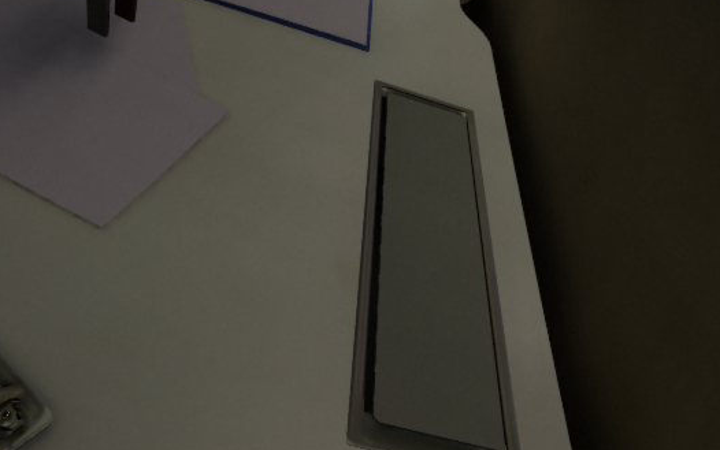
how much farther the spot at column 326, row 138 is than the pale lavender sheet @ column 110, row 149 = 12cm
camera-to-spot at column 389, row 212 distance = 63cm
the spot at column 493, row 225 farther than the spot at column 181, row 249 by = 16cm
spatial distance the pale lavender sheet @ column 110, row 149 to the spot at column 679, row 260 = 50cm
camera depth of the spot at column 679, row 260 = 50cm
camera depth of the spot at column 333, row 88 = 76cm
